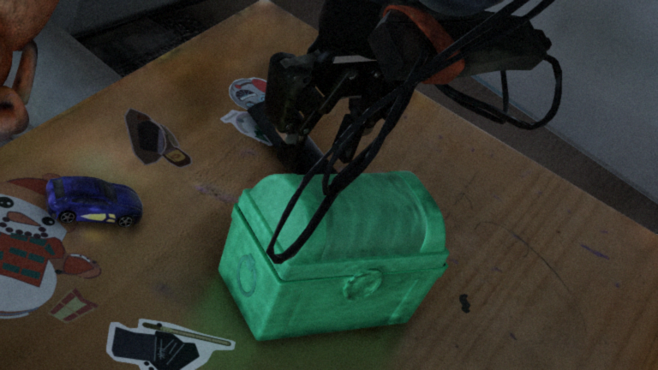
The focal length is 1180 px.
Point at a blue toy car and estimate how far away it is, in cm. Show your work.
Position in the image: (89, 205)
Opposite edges: (44, 197), (142, 204)
Size in pixels = √((142 - 44)² + (204 - 197)²) = 98 px
Actual size ≈ 6.9 cm
Depth = focal length × actual size / size in pixels = 1180 × 6.9 / 98 = 83.1 cm
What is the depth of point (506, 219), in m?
1.022
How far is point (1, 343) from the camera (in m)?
0.714
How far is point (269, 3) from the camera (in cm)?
117.1
